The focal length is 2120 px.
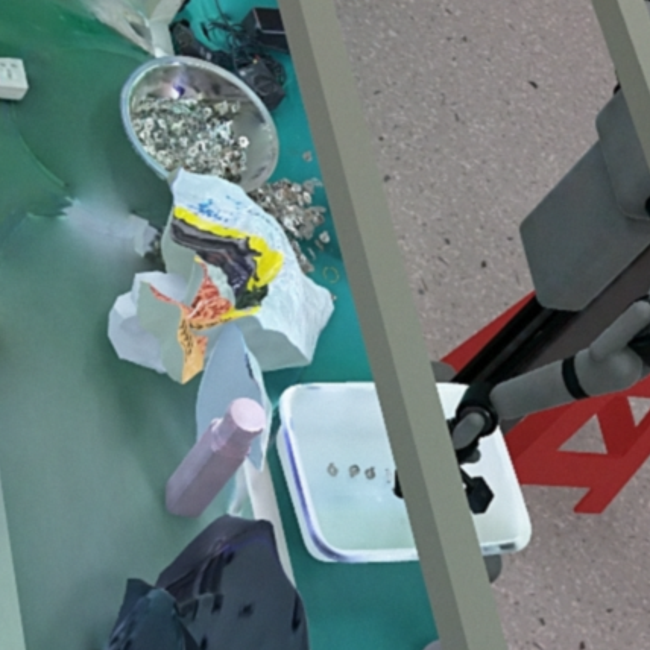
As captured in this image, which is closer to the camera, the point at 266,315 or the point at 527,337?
the point at 266,315

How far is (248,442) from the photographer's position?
2.909 m

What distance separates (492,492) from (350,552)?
0.867 feet

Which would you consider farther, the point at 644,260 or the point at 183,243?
the point at 644,260

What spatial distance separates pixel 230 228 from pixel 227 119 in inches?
12.09

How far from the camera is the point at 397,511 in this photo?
3239 mm

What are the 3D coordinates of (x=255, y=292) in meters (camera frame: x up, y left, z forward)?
(0.049, 0.104, 3.201)

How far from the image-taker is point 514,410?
3009mm

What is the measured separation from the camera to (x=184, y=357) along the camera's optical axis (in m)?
3.010

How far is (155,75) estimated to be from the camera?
134.00 inches

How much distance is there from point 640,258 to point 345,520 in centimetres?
65.7

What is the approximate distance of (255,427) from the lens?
288.5 cm

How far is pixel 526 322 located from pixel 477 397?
672 mm

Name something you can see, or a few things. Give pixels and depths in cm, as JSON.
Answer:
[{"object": "metal bowl", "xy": [184, 87], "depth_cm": 345.3}, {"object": "pink water bottle", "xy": [201, 473], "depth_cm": 295.9}, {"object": "crumpled white sack", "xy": [227, 228], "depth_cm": 323.1}]

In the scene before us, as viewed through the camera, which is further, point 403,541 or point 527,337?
point 527,337

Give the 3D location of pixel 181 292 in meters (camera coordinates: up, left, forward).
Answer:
(0.049, 0.215, 3.169)

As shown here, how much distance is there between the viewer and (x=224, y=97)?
3.468m

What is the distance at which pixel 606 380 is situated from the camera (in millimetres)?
2926
